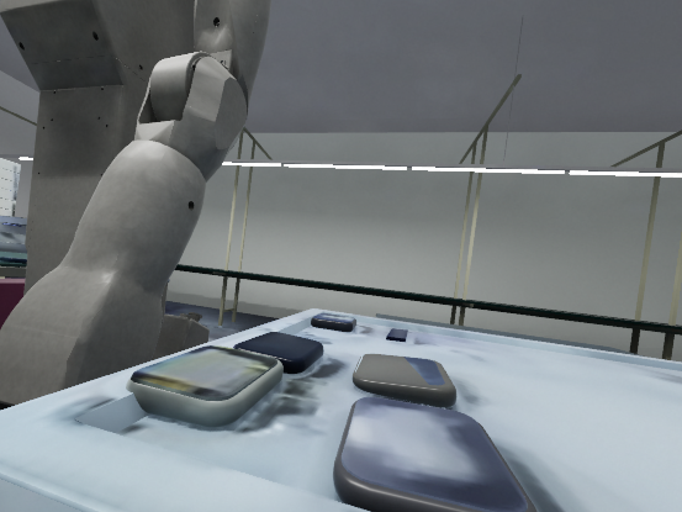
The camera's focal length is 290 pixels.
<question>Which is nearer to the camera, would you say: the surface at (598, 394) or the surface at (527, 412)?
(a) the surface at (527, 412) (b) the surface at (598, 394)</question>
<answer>(a) the surface at (527, 412)</answer>
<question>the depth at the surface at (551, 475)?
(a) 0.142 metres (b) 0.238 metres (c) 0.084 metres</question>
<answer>(c) 0.084 metres</answer>
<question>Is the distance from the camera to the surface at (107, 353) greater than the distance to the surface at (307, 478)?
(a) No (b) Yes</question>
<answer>(b) Yes</answer>
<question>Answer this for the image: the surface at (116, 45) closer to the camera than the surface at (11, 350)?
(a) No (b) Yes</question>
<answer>(a) No</answer>
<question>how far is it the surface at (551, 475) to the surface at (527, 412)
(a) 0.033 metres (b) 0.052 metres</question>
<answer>(b) 0.052 metres</answer>
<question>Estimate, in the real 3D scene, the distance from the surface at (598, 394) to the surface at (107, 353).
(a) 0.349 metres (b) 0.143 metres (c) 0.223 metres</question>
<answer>(a) 0.349 metres</answer>
